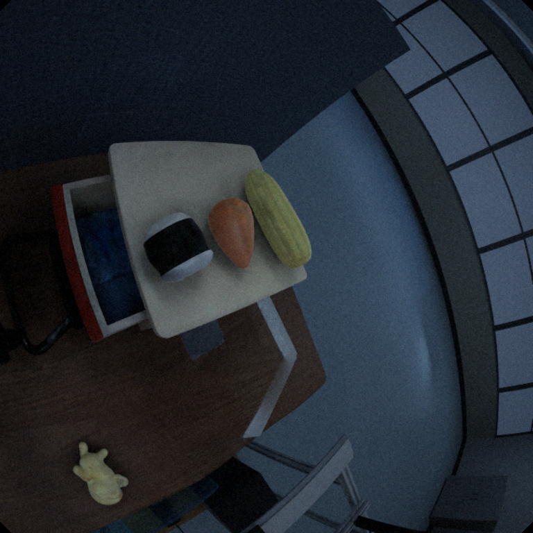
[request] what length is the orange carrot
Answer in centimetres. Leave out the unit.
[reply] 4.4
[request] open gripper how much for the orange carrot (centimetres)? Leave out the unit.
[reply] 2.9
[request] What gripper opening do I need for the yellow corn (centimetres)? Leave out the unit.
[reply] 3.1
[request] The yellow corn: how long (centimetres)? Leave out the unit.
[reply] 9.0
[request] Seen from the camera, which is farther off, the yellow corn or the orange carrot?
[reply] yellow corn
